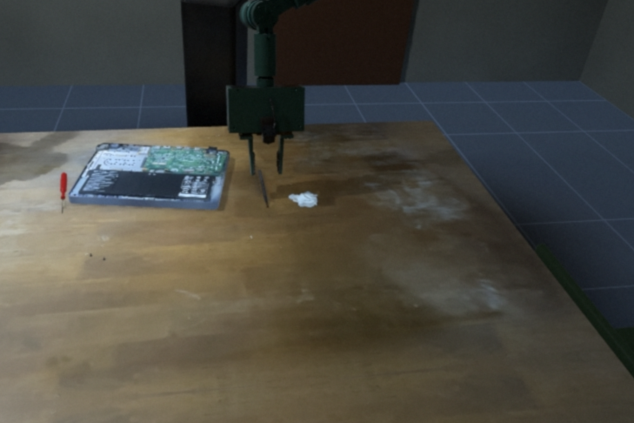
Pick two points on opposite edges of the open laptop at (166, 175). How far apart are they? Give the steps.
Physical size ≈ 30.2 cm
Edges: (81, 172), (224, 178)
Apparent size = sqrt((224 - 81)^2 + (178 - 172)^2) = 143 px
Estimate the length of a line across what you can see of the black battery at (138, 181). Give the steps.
Physical size ≈ 25.8 cm
Edges: (86, 179), (212, 186)
Apparent size = sqrt((212 - 86)^2 + (186 - 179)^2) = 126 px
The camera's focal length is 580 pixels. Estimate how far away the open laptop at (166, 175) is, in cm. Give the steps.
Distance from the camera = focal length * physical size / apparent size = 580 * 30.2 / 143 = 122.5 cm
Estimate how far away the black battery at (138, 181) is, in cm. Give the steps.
Distance from the camera = focal length * physical size / apparent size = 580 * 25.8 / 126 = 118.8 cm
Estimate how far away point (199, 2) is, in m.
1.388
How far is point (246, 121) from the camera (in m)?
1.122
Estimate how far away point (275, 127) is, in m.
1.135
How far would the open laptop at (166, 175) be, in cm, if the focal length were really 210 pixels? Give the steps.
Distance from the camera = focal length * physical size / apparent size = 210 * 30.2 / 143 = 44.3 cm
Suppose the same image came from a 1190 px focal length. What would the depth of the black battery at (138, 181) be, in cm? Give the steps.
Distance from the camera = focal length * physical size / apparent size = 1190 * 25.8 / 126 = 243.7 cm
